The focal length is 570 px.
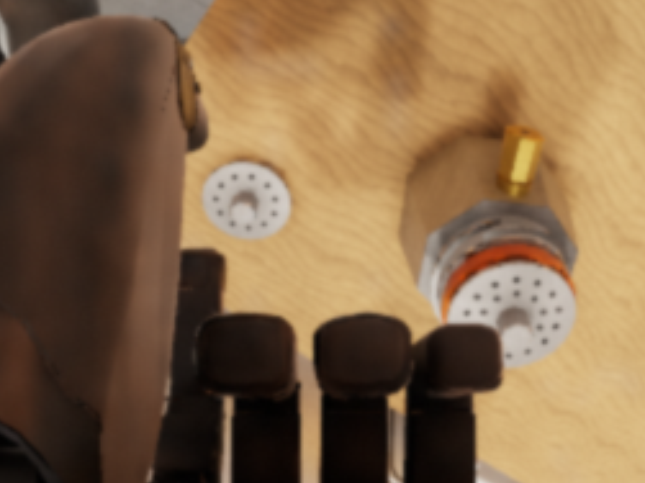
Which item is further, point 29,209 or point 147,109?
point 147,109

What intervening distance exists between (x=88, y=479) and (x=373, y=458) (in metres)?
0.09

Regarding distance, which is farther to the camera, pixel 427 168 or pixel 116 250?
pixel 427 168

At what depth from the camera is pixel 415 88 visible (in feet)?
0.75

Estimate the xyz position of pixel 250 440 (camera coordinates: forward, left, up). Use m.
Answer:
(0.125, 0.016, -0.046)

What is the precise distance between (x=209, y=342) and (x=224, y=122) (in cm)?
17.1

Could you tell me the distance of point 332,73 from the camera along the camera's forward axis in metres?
0.23

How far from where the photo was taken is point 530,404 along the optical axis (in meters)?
0.34

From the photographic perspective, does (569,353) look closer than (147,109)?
No

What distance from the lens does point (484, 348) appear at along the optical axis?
0.10 meters

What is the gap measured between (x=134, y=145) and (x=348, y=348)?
5.0 cm

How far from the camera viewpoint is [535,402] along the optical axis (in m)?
0.34

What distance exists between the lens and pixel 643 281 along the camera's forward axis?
0.905 feet

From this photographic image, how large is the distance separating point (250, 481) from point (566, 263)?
0.489 feet

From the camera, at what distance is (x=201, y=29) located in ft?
0.72

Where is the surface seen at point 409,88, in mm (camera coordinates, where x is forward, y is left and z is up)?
(230, -37, 64)

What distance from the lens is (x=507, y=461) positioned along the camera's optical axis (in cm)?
37.4
